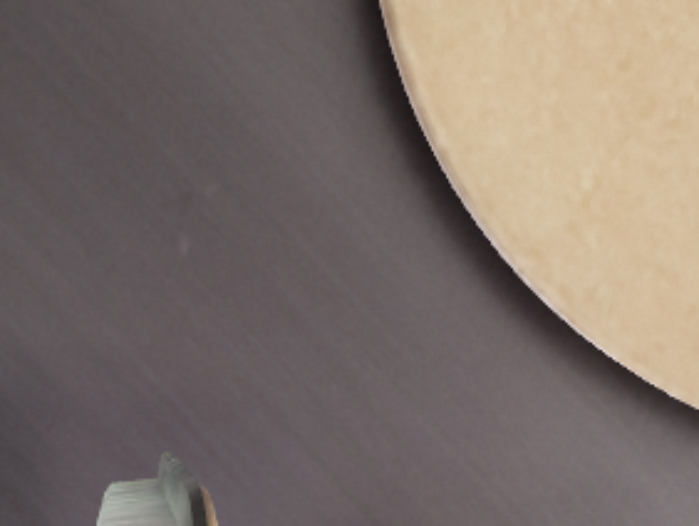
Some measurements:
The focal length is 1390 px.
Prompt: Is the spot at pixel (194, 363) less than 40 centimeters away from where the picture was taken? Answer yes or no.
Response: yes

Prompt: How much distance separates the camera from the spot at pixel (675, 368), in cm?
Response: about 23.1 centimeters

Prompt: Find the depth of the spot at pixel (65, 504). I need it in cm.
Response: about 21.2 centimeters

